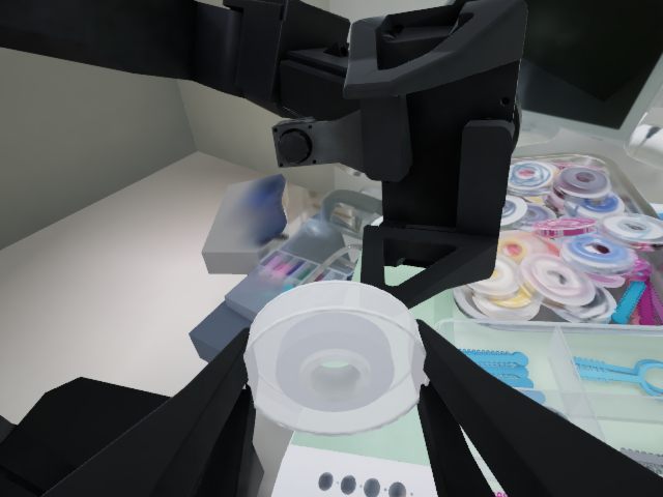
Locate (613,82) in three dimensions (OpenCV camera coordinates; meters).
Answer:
(0.468, -0.276, 0.604)

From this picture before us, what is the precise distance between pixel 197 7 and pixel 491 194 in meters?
0.421

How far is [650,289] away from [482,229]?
247mm

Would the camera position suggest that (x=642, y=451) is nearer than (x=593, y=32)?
Yes

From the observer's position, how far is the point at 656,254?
331 mm

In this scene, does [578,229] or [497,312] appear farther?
[578,229]

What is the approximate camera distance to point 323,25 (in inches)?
14.07

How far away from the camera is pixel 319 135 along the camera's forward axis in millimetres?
218

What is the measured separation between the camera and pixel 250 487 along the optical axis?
0.913 metres

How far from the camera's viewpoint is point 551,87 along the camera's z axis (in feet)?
2.222

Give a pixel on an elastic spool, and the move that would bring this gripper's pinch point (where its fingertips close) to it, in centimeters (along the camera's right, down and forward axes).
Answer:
(617,224), offset (26.3, -5.0, 22.5)

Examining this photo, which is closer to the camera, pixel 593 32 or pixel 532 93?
pixel 593 32

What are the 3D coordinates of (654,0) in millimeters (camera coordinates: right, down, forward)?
(439, -337, 495)

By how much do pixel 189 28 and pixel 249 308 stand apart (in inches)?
25.29

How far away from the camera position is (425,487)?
0.239m

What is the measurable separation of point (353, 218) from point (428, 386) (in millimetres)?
1232

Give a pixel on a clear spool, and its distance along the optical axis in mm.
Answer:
(289, 342), 89 mm

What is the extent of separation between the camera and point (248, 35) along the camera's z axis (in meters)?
0.376

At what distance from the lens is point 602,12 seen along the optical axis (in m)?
0.537
